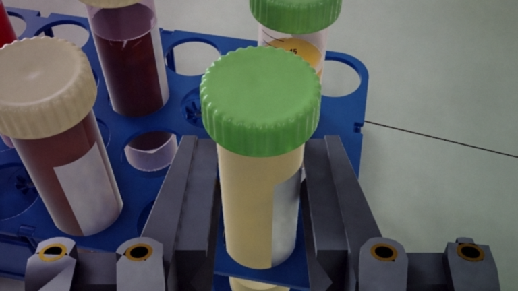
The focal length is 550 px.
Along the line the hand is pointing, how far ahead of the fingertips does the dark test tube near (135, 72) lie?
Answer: 0.062 m
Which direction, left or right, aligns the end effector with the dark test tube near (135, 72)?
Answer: left
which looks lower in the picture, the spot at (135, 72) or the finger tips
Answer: the finger tips
